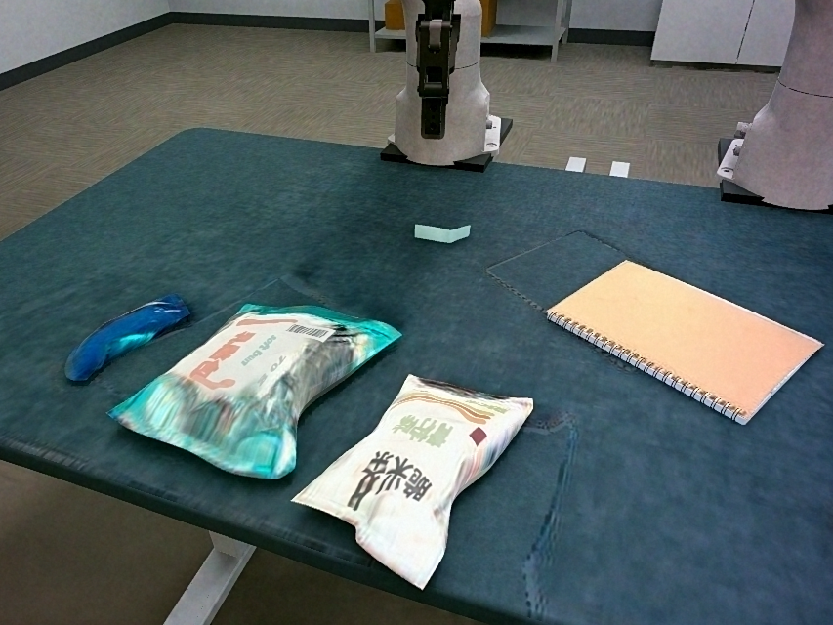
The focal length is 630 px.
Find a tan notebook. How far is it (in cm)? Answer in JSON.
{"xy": [691, 334], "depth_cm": 63.2}
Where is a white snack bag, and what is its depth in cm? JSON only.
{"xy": [403, 493], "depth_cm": 45.3}
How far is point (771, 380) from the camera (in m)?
0.575
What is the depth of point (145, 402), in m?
0.558
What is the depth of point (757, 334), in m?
0.627
